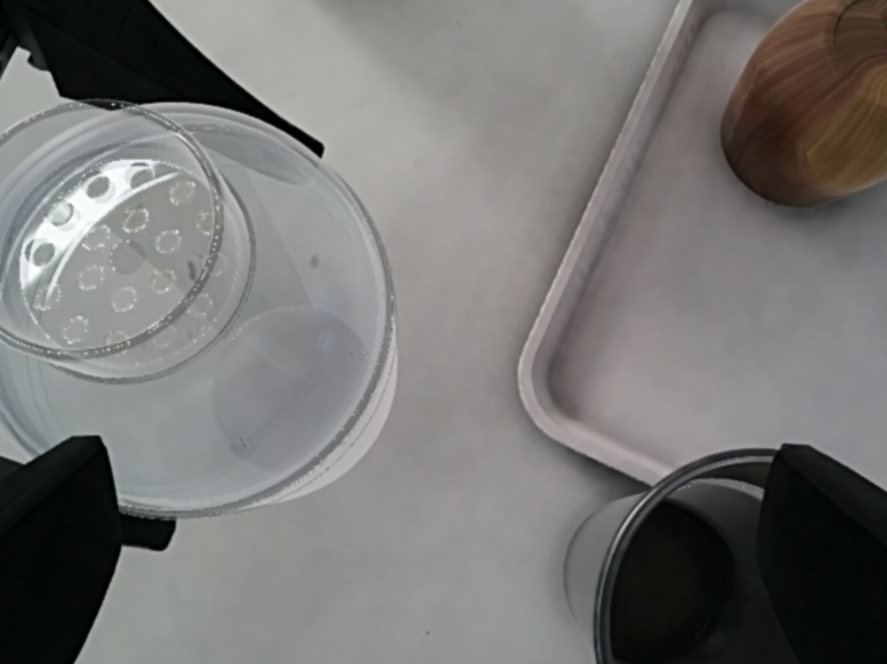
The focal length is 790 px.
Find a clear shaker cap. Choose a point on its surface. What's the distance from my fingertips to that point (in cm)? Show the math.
Where the fingertips would meet: at (441, 494), depth ≈ 12.2 cm
Clear shaker cap: at (259, 328), depth ≈ 13.1 cm
Forward = object depth − fingertip depth = 13.1 − 12.2 = 0.9 cm
Right of the fingertips ≈ -3.0 cm
Down from the fingertips ≈ -2.5 cm
Distance = √(forward² + right² + down²) = √(0.9² + (-3.0)² + (-2.5)²) = 4.0 cm
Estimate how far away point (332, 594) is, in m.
0.311
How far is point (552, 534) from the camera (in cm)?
31.8
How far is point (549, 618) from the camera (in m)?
0.311
